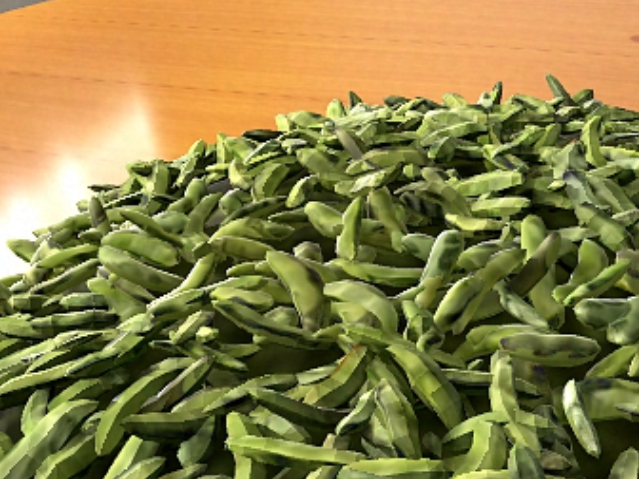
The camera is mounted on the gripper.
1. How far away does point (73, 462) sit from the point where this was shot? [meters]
0.388 meters
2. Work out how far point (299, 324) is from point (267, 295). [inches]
0.9 inches
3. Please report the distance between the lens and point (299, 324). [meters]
0.447 meters
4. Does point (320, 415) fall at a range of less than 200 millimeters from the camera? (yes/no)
no
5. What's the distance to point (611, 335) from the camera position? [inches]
15.0 inches
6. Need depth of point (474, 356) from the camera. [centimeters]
40.7 centimeters
